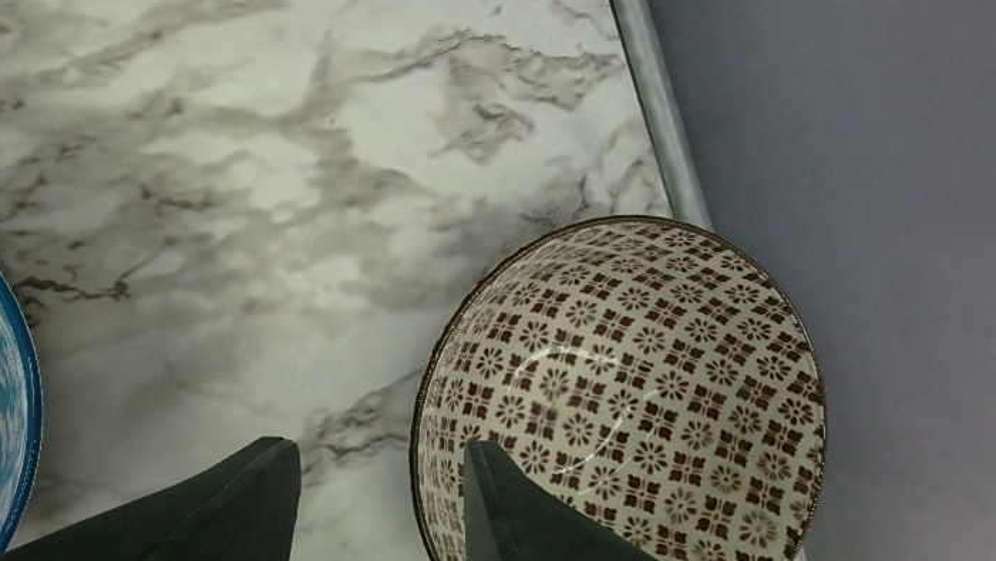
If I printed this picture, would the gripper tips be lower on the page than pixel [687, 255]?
Yes.
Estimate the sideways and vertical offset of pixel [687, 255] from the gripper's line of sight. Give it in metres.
0.079 metres right, 0.050 metres up.
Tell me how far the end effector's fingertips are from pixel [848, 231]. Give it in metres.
0.192 metres.
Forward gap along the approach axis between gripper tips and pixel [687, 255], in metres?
0.055 metres.
